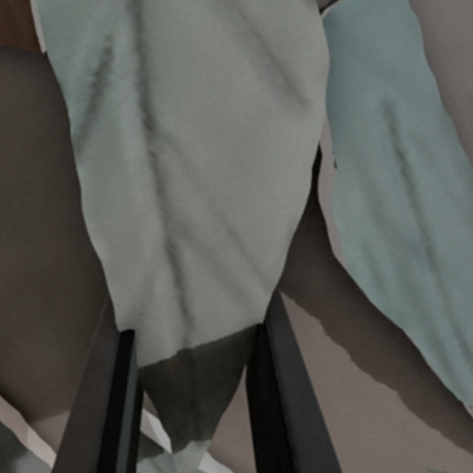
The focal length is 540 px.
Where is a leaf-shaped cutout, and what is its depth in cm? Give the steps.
Pixel: (232, 95)
Edge pixels: (70, 132), (329, 56)
Span in the image = sqrt((329 - 70)^2 + (132 - 56)^2) = 270 px
Actual span: about 4.4 cm
Distance from the camera = focal length * actual span / span in the image = 540 * 4.4 / 270 = 8.8 cm
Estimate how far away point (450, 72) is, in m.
0.117
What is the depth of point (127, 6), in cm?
8.1
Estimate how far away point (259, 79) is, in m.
0.086
